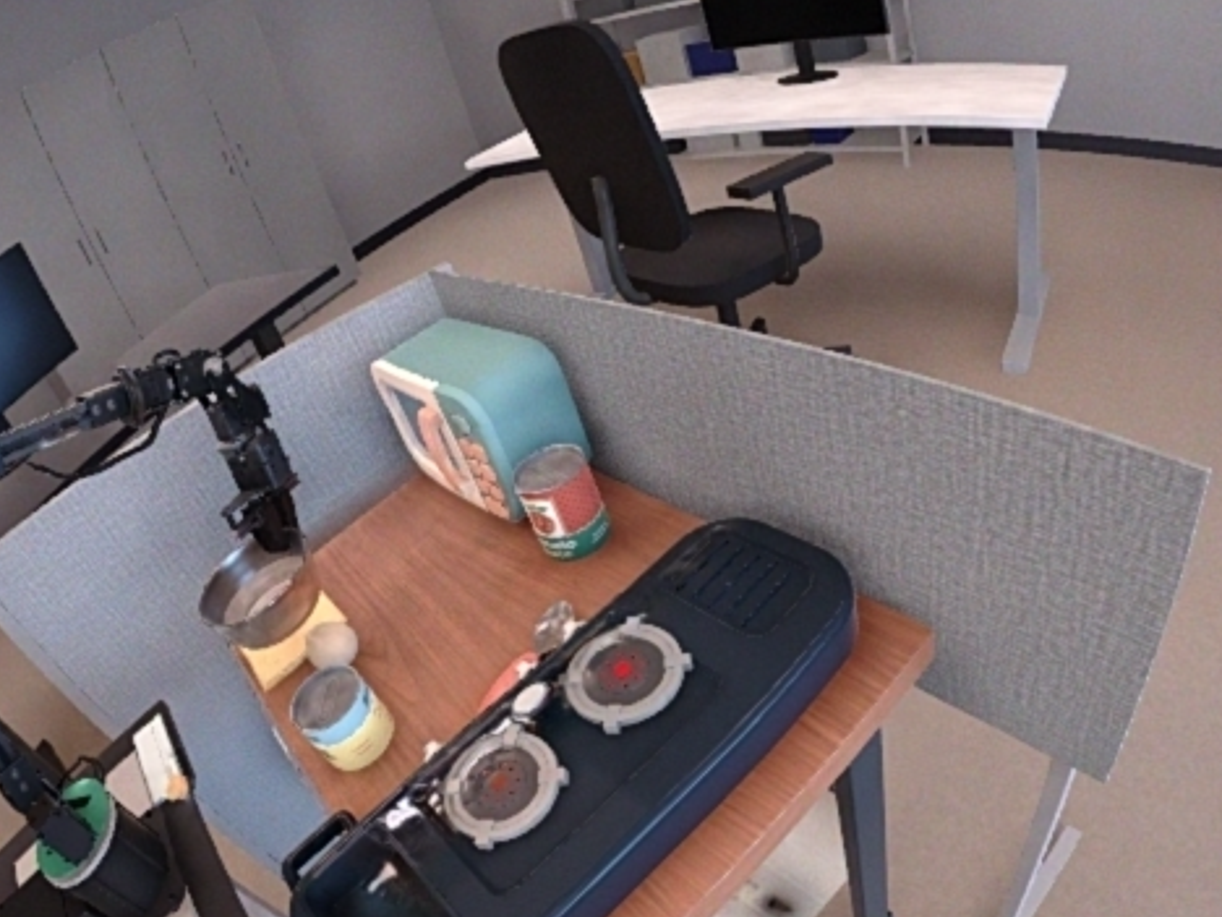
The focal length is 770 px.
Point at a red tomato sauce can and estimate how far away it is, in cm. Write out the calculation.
Position in the image: (573, 510)
Edge pixels: (537, 532), (600, 501)
Size in the image = √((600 - 537)² + (532 - 501)²) = 70 px
Physical size ≈ 6.1 cm
Distance = focal length · physical size / size in the image = 770 · 6.1 / 70 = 67.1 cm
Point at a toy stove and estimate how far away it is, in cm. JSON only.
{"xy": [513, 839], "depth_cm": 43.6}
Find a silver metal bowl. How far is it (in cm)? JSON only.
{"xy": [241, 586], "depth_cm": 62.5}
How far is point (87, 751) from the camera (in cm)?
168.1
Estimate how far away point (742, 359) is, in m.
0.51
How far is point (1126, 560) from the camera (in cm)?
37.7
